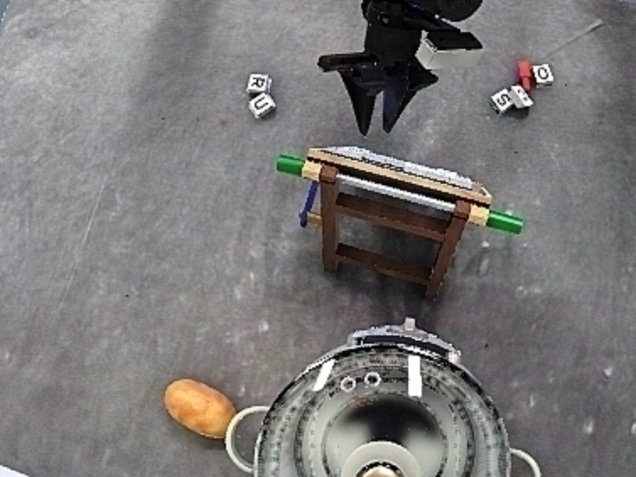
| est. distance point x=333, y=231 to the orange brown potato @ x=191, y=410 (cm) | 25.4 |
| real distance the green electric pot @ x=434, y=344 to the panel @ x=456, y=184 (cm) | 15.1 |
| the orange brown potato @ x=191, y=410 distance to camera (cm) | 59.4 |
| the green electric pot @ x=434, y=344 distance to camera (cm) | 51.5 |
